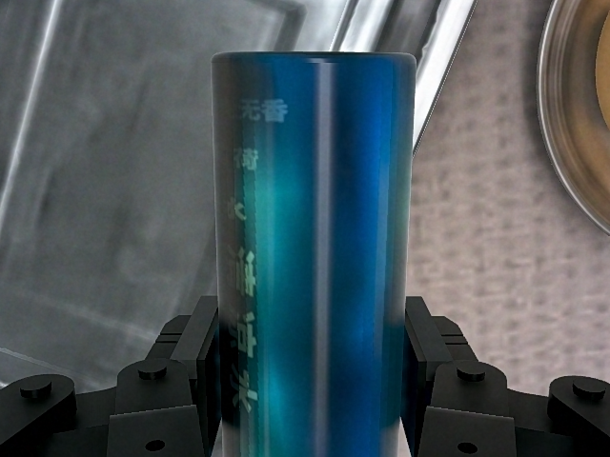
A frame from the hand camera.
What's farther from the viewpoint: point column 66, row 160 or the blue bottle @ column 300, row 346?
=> point column 66, row 160
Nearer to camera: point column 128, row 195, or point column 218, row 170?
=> point column 218, row 170
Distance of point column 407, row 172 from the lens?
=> about 12.2 cm
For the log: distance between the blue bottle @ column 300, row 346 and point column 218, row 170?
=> about 3.6 cm
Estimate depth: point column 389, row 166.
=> about 11.6 cm
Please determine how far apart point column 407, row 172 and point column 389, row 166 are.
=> about 0.8 cm
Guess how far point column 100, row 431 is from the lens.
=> about 10.6 cm
